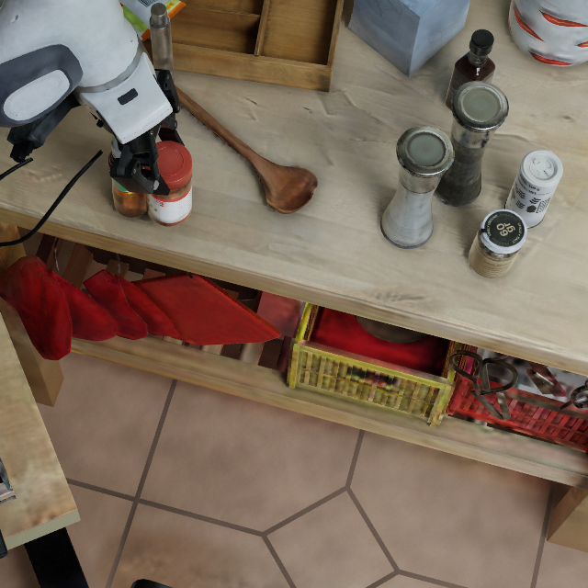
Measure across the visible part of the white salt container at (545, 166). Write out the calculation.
True size ≈ 5.0 cm
Opposite edges: (514, 179), (552, 196)
Size in the image = √((552 - 514)² + (196 - 179)²) = 42 px
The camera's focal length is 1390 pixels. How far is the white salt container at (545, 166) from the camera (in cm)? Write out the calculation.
Depth = focal length · true size / size in the image = 1390 · 5.0 / 42 = 165.5 cm
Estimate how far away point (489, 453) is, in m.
2.19
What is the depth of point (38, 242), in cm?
268.0
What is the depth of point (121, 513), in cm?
250.4
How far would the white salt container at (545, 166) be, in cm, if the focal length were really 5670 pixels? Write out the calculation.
Depth = focal length · true size / size in the image = 5670 · 5.0 / 42 = 675.0 cm
